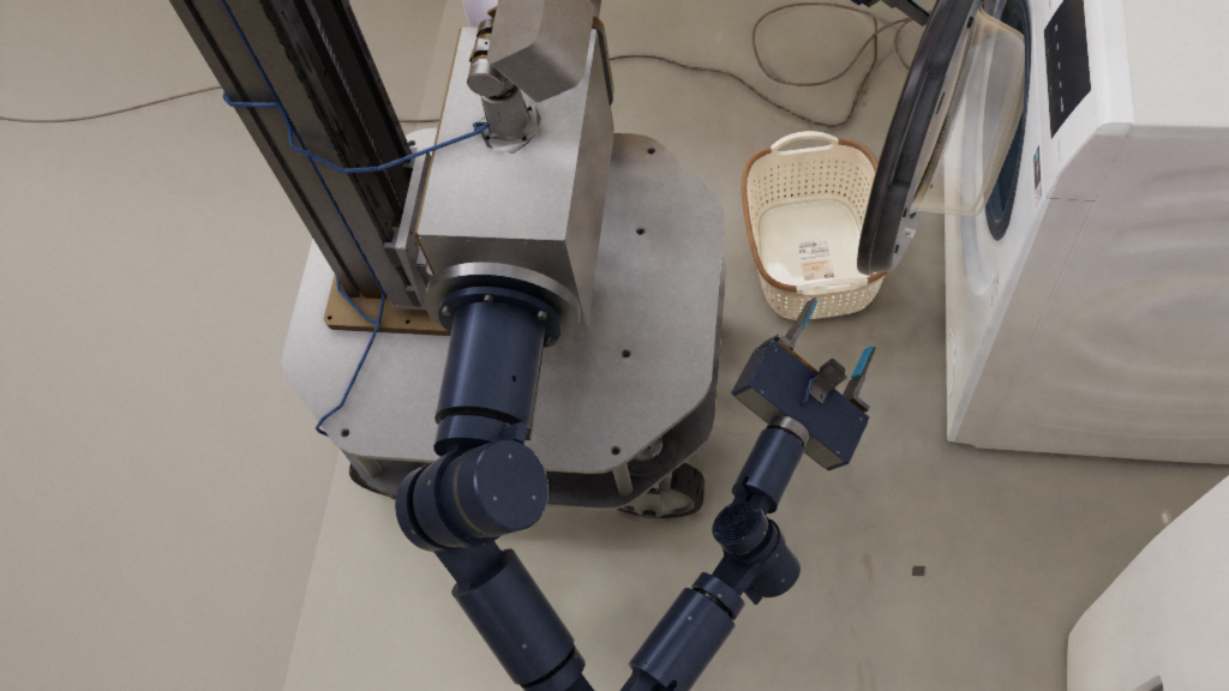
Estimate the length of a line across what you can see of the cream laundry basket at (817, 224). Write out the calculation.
Real span ≈ 31.6 cm
Edge pixels: (805, 132), (821, 317)
Span in the image = √((821 - 805)² + (317 - 132)²) = 186 px
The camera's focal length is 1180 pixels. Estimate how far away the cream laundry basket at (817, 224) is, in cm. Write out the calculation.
Depth = focal length · real span / span in the image = 1180 · 31.6 / 186 = 200.5 cm
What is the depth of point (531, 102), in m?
1.340
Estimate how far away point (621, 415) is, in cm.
154.4
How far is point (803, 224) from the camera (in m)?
2.103
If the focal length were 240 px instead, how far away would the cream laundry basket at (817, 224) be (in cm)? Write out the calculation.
Depth = focal length · real span / span in the image = 240 · 31.6 / 186 = 40.8 cm
